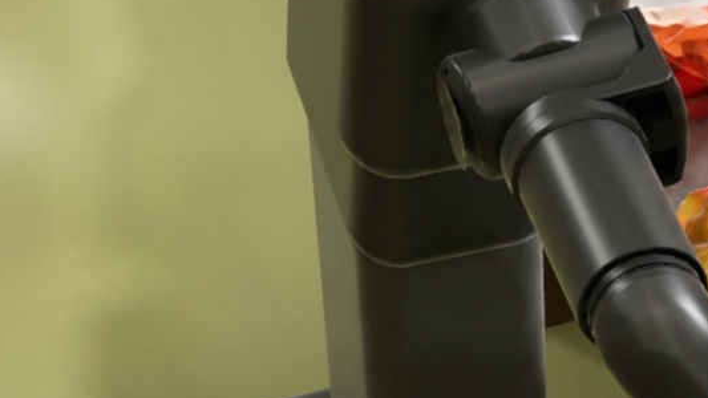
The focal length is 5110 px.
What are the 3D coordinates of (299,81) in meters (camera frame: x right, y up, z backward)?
(-0.039, 0.085, -3.686)

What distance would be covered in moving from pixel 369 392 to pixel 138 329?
34.34 inches

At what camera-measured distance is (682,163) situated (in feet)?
10.840

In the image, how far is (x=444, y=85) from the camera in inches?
130.36

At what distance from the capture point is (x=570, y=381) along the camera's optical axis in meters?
4.592

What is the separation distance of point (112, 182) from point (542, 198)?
1.575m

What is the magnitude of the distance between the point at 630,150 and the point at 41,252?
5.099 ft

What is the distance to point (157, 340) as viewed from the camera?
4641 mm

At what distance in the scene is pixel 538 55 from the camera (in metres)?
3.294

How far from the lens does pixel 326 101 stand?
11.831ft

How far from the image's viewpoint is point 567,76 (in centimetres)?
328.9

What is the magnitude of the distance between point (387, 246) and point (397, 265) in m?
0.029

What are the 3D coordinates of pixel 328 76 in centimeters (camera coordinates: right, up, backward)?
(-1.7, 8.3, -345.5)

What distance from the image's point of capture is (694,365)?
3.090 meters

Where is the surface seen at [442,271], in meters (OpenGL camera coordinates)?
(0.064, -0.052, -3.677)

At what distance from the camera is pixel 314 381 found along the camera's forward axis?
4605mm

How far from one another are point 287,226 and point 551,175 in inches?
59.42
